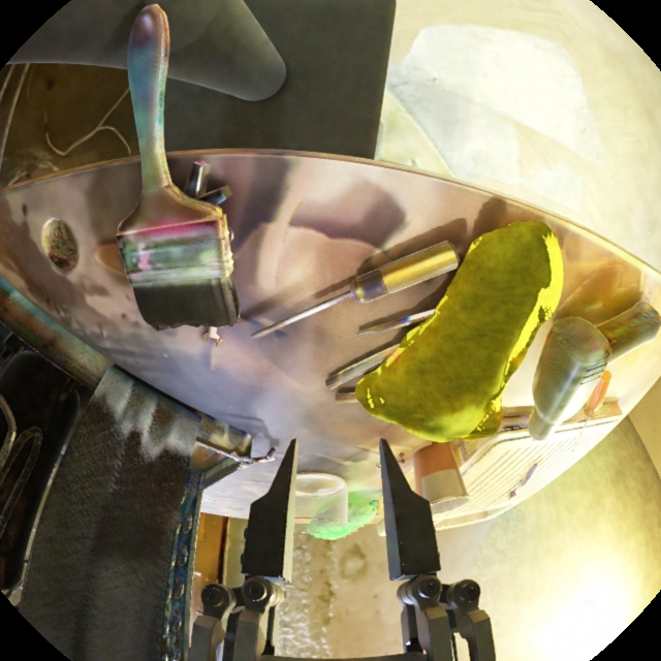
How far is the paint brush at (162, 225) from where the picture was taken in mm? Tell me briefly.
The depth is 139 millimetres.
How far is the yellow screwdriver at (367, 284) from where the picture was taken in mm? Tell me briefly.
178 millimetres from the camera.
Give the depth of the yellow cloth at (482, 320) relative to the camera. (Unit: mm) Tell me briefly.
Depth: 165 millimetres.
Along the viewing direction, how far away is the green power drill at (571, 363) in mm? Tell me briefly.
About 180 millimetres.
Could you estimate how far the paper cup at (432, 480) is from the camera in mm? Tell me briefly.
Somewhere near 307 millimetres.
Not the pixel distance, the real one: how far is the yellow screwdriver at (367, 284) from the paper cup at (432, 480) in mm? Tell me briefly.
Around 269 millimetres, point to point.
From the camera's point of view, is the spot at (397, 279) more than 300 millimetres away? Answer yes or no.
No.
